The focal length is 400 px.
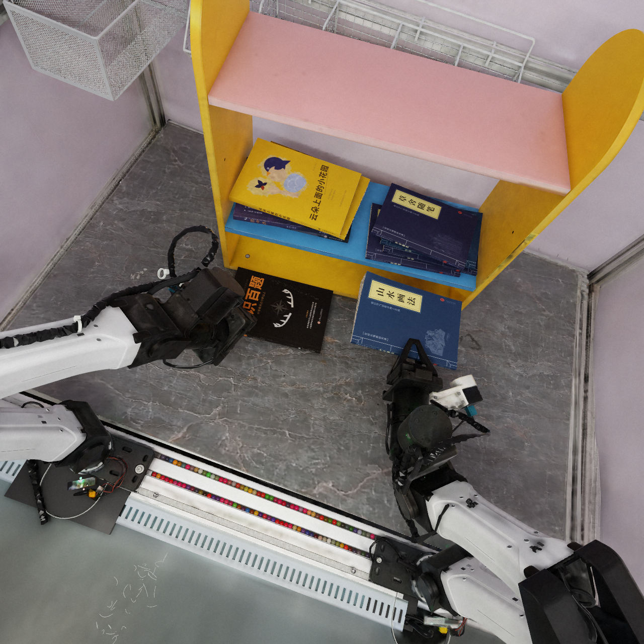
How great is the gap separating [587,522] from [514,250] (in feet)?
1.89

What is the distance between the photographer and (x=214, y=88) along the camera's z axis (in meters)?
0.52

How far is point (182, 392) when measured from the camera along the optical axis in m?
0.76

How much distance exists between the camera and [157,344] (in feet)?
1.59

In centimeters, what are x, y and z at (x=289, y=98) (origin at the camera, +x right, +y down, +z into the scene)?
(-4.3, -29.2, 52.9)

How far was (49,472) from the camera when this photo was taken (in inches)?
26.36

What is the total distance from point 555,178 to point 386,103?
0.804 ft

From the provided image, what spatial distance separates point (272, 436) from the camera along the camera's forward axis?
0.74 meters

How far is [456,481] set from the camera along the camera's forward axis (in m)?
0.54

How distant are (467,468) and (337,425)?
25.9cm

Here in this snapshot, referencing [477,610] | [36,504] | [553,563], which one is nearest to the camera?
[553,563]

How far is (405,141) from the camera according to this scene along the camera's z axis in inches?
20.67

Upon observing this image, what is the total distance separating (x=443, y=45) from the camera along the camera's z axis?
26.96 inches

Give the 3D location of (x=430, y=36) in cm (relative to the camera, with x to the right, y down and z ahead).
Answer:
(18.4, -48.4, 68.7)

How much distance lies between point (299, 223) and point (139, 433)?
47.8 cm

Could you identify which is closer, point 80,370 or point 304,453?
point 80,370

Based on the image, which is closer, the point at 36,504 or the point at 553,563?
the point at 553,563
